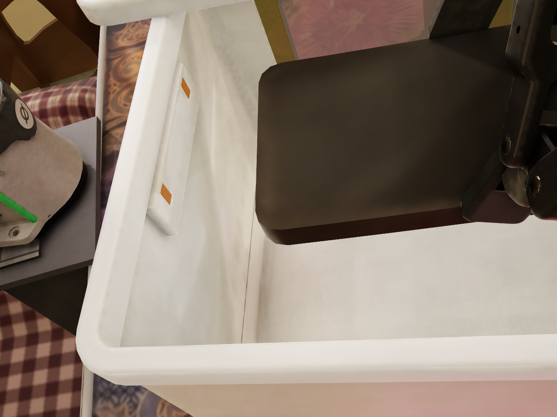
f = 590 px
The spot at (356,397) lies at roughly 34 centimeters from the camera.
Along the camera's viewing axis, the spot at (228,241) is 55 centimeters out.
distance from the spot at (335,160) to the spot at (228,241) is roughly 33 centimeters
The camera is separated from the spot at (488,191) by 18 centimeters.
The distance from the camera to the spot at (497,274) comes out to 57 centimeters.
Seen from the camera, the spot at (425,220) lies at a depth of 21 centimeters.
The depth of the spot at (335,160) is 23 centimeters.
